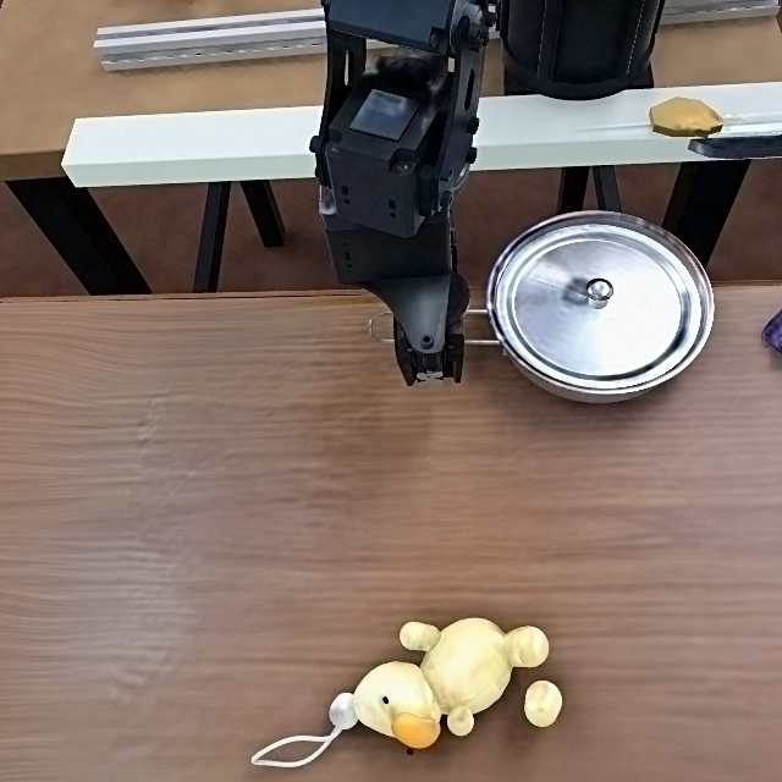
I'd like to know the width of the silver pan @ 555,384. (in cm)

11cm.

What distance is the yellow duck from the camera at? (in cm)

30cm.

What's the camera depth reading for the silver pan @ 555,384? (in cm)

35cm.

